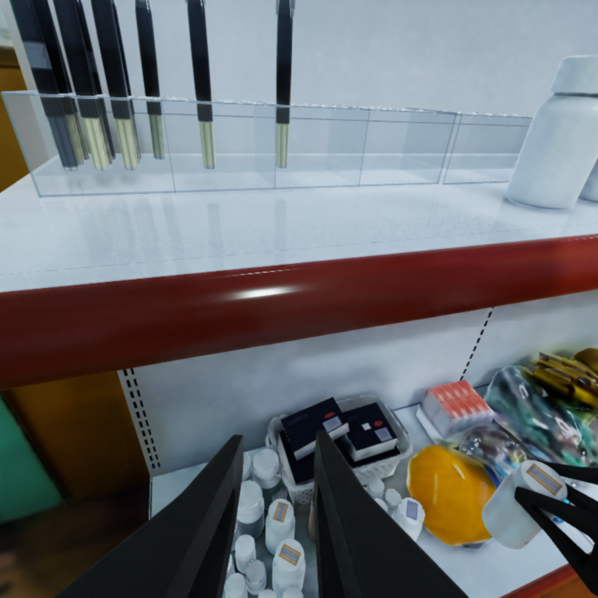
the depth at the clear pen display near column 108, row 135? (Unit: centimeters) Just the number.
19.6
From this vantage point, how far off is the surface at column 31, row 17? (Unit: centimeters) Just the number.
17.0
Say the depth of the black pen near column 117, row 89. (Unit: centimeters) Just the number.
19.4
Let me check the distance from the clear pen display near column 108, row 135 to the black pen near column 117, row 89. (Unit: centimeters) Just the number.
2.7
